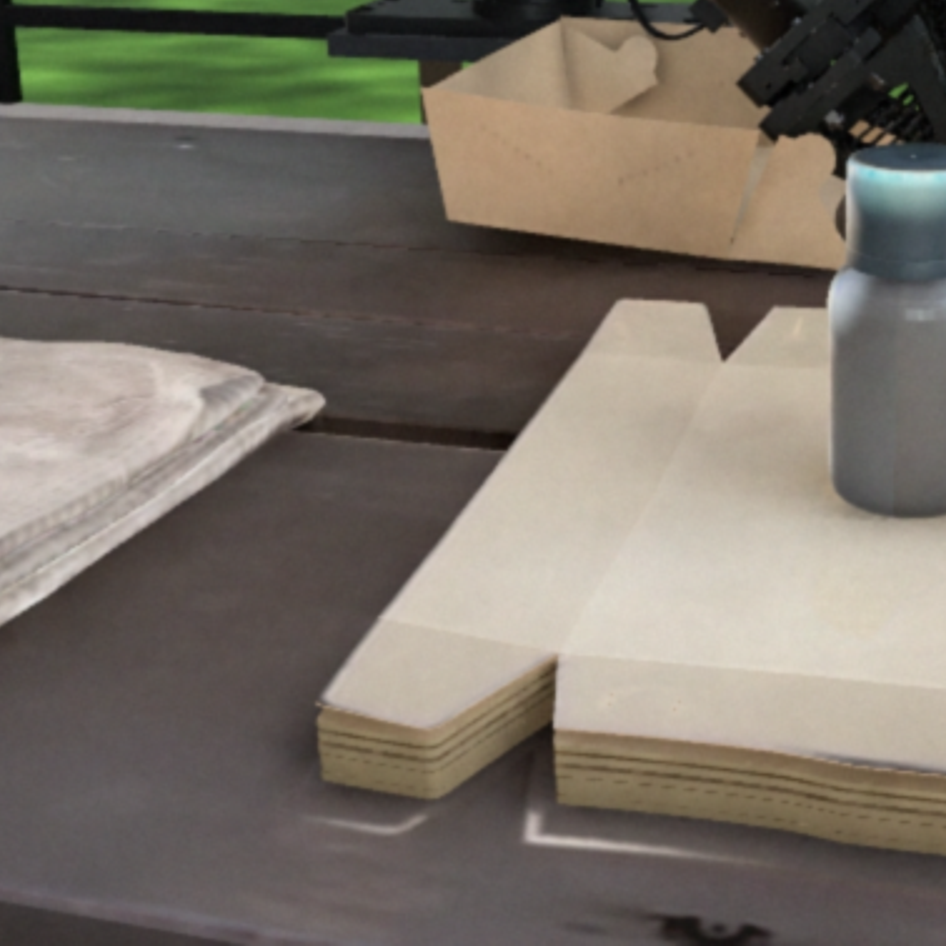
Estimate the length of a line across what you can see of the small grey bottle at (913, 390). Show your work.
Physical size ≈ 5.8 cm
Edge pixels: (913, 280), (913, 518)
Size in the image = 518 - 280 = 238 px
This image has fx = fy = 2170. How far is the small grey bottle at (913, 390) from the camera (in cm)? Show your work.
Distance from the camera = focal length × physical size / size in the image = 2170 × 5.8 / 238 = 52.9 cm
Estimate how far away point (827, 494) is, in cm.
53.7
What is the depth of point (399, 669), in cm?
44.6
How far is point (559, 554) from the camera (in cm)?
50.3
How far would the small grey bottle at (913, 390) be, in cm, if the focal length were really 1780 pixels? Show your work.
Distance from the camera = focal length × physical size / size in the image = 1780 × 5.8 / 238 = 43.4 cm
